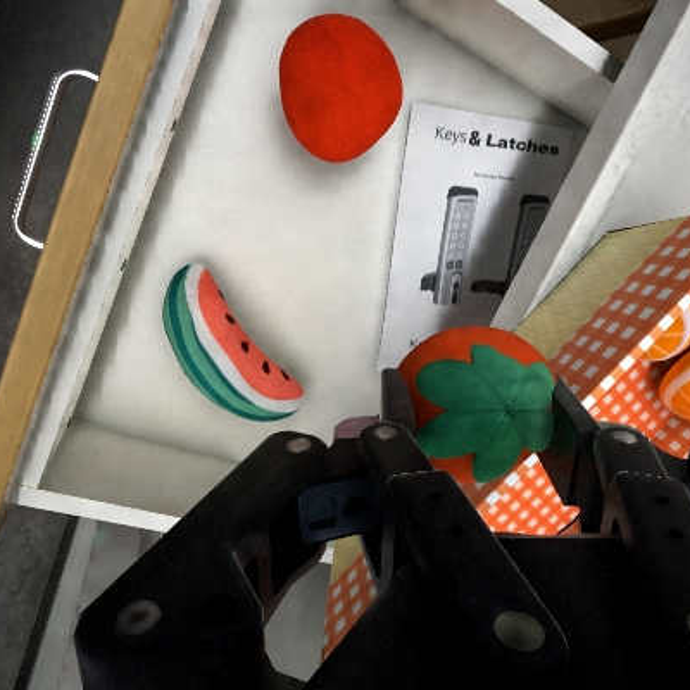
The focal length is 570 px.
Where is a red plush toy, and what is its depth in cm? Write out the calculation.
Position in the image: (359, 92)
Opposite edges: (283, 105), (398, 66)
Span in pixels = sqrt((398 - 283)**2 + (105 - 66)**2) = 121 px
Actual span ~ 7.2 cm
Depth = focal length * actual span / span in pixels = 570 * 7.2 / 121 = 33.9 cm
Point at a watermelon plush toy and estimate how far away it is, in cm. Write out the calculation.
Position in the image: (257, 395)
Opposite edges: (168, 286), (275, 420)
Span in pixels = sqrt((275 - 168)**2 + (420 - 286)**2) = 171 px
Actual span ~ 12.0 cm
Depth = focal length * actual span / span in pixels = 570 * 12.0 / 171 = 40.0 cm
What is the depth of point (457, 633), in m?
0.072
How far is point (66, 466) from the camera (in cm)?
37.2
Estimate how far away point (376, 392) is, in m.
0.489
